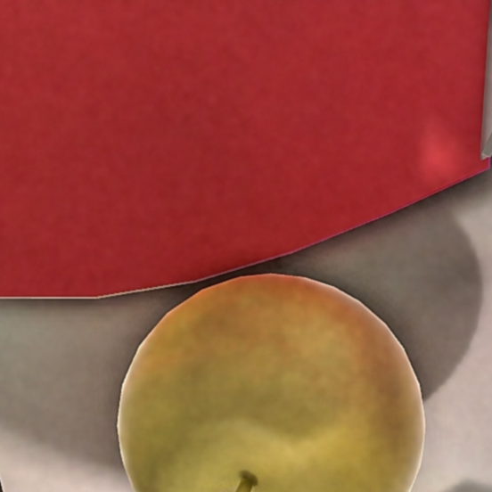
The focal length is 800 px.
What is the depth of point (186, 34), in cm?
11.8
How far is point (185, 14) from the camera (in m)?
0.117
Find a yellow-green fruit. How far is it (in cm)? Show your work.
Pixel: (252, 462)
Edge pixels: (119, 407), (423, 441)
Size in pixels = √((423 - 119)² + (441 - 407)²) = 306 px
Real size ≈ 4.4 cm
Distance = focal length × real size / size in pixels = 800 × 4.4 / 306 = 11.5 cm
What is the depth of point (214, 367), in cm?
10.6
